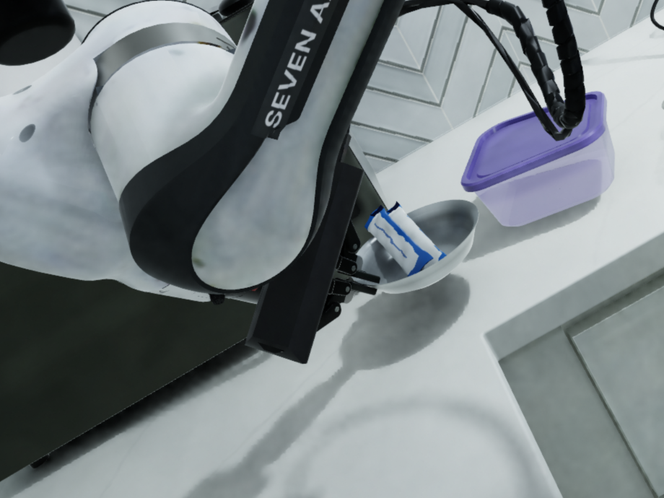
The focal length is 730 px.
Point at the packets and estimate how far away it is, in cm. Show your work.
Position in the image: (414, 250)
Edge pixels: (388, 252), (417, 226)
Apparent size = √((417 − 388)² + (252 − 226)²) = 39 px
Actual size ≈ 3.9 cm
Distance from the camera = focal length × actual size / apparent size = 730 × 3.9 / 39 = 73.0 cm
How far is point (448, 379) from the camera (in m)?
0.58
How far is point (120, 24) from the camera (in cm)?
39.2
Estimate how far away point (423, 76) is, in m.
1.18
